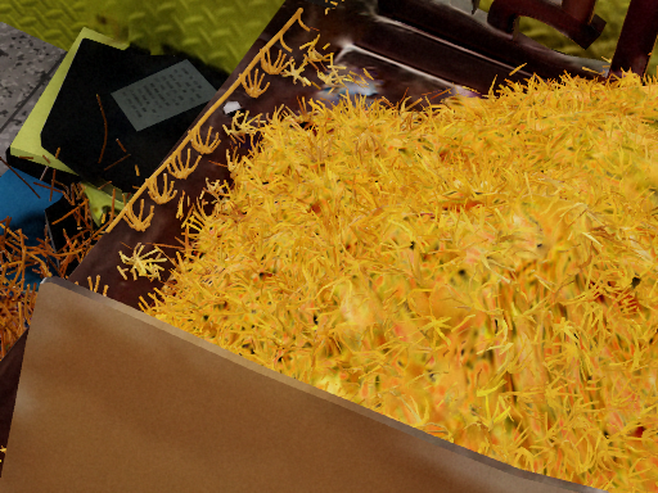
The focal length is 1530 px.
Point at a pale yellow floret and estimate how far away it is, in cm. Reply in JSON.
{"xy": [136, 261], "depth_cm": 109.5}
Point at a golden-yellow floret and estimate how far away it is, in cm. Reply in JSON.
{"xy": [202, 147], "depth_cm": 117.5}
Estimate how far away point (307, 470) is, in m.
0.625
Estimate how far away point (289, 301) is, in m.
0.958
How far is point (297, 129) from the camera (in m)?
1.180
